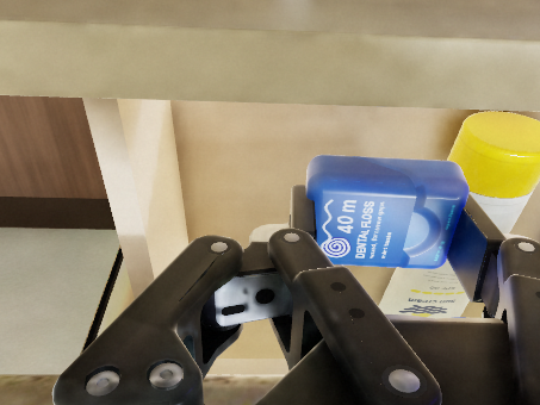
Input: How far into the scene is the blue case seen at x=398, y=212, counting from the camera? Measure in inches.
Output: about 5.9 in
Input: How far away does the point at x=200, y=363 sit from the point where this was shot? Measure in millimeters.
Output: about 109 mm
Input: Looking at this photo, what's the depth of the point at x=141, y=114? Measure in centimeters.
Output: about 17.1 cm
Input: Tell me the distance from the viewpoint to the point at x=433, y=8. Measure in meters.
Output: about 0.121 m
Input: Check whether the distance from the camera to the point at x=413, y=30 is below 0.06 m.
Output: nope
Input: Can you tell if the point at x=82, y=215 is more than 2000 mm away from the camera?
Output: nope
